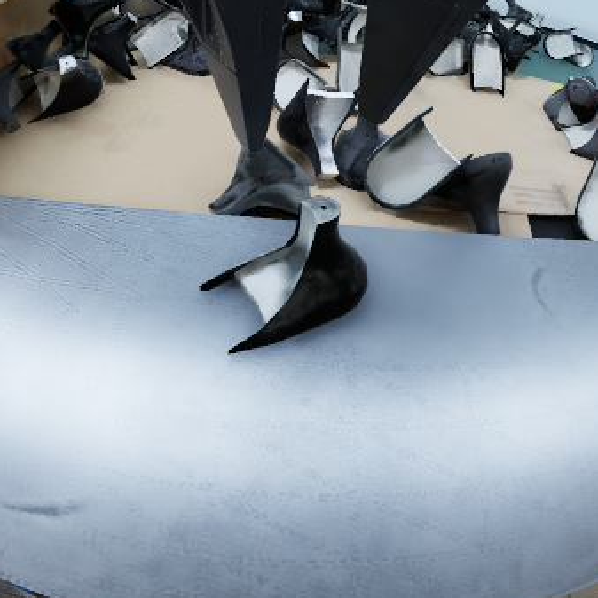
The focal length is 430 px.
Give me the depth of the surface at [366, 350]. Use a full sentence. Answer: The surface at [366, 350] appears at a camera distance of 18.1 centimeters.
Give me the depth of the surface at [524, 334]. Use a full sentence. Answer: The surface at [524, 334] appears at a camera distance of 19.2 centimeters.
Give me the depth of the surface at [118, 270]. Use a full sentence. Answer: The surface at [118, 270] appears at a camera distance of 18.9 centimeters.
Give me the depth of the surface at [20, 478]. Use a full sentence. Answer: The surface at [20, 478] appears at a camera distance of 12.7 centimeters.
